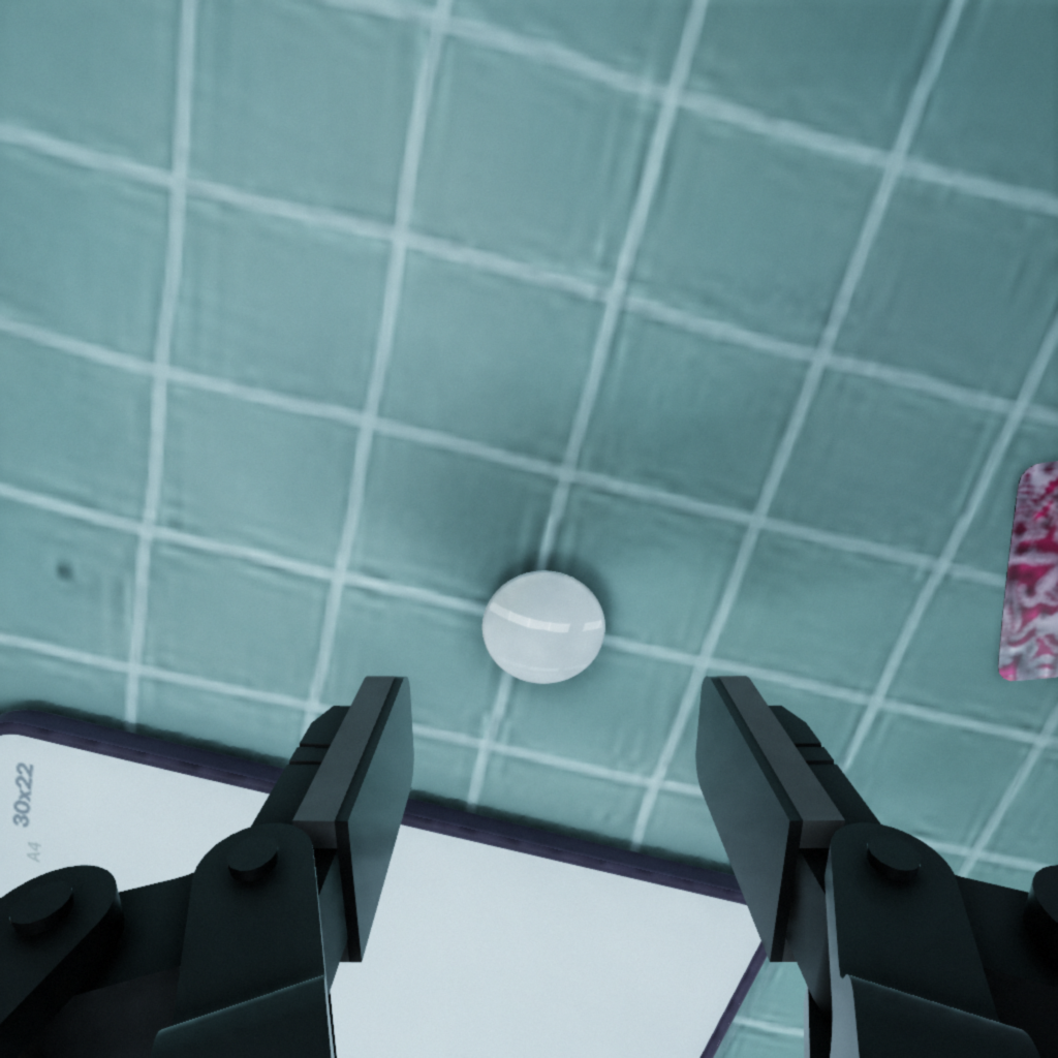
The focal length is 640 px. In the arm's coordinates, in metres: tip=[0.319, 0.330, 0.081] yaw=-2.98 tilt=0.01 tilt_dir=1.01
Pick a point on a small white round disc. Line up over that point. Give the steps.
Small white round disc: pixel (541, 607)
Going straight down, the gripper lands at: (550, 629)
Offset right in the picture ≈ -0.002 m
Offset up in the picture ≈ 0.005 m
Picture right, in the arm's axes = (cos(yaw), sin(yaw)) = (cos(-2.98), sin(-2.98)) = (-0.987, -0.161)
Picture up, in the arm's axes = (-sin(yaw), cos(yaw)) = (0.161, -0.987)
Move = offset right * picture right + offset up * picture up = -0.002 * (-0.987, -0.161) + 0.005 * (0.161, -0.987) = (0.003, -0.005) m
Goal = tip + move = (0.319, 0.330) + (0.003, -0.005) = (0.322, 0.325) m
Distance to move = sqrt(0.003^2 + (-0.005)^2) = 0.006 m
Lined up to begin with (within 0.02 m)? 0.006 < 0.02, so yes
